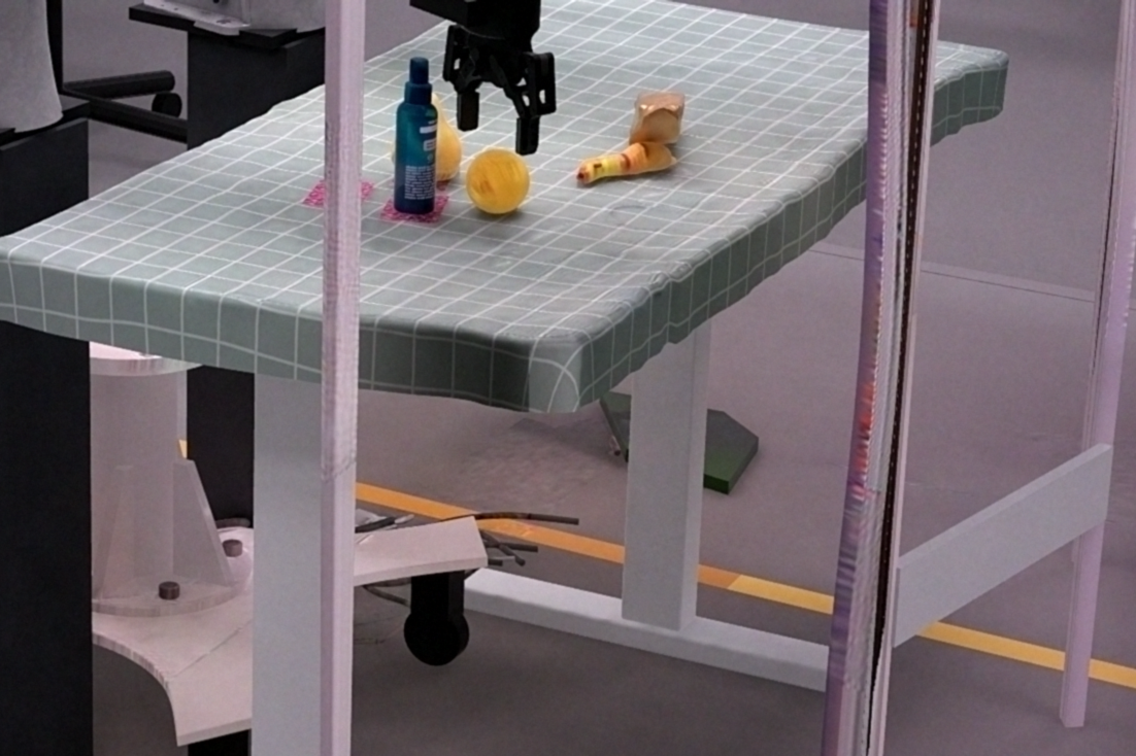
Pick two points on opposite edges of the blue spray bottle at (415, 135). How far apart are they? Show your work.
Actual size ~ 12.8 cm
Edges: (413, 214), (417, 84)
Size in pixels = sqrt((417 - 413)**2 + (214 - 84)**2) = 130 px
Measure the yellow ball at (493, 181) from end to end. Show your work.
Actual size ~ 6.3 cm
Edges: (464, 181), (529, 181)
Size in pixels = 529 - 464 = 65 px
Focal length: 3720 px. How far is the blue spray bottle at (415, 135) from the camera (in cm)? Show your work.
Depth = focal length * actual size / size in pixels = 3720 * 12.8 / 130 = 366.3 cm
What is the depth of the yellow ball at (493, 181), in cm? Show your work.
Depth = focal length * actual size / size in pixels = 3720 * 6.3 / 65 = 360.6 cm
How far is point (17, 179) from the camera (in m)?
3.827
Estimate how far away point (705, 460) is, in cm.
506.3
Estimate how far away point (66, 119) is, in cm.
389.3
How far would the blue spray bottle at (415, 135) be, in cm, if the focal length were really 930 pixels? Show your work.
Depth = focal length * actual size / size in pixels = 930 * 12.8 / 130 = 91.6 cm
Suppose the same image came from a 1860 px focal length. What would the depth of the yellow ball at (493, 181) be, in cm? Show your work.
Depth = focal length * actual size / size in pixels = 1860 * 6.3 / 65 = 180.3 cm
